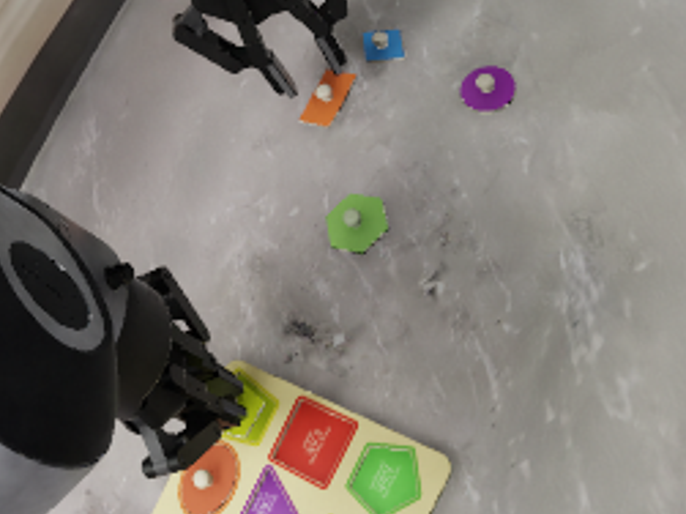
- camera range to the spot at (88,490): 19 inches.
- estimated depth of the spot at (435,209): 19 inches.
- depth excess of the spot at (239,102) over the spot at (662,4): 4 inches.
- the spot at (427,127) depth value: 20 inches.
- camera-to-spot at (681,42) distance: 18 inches.
- true distance the spot at (88,490) to the spot at (239,102): 14 inches.
- the spot at (225,340) depth estimate: 20 inches.
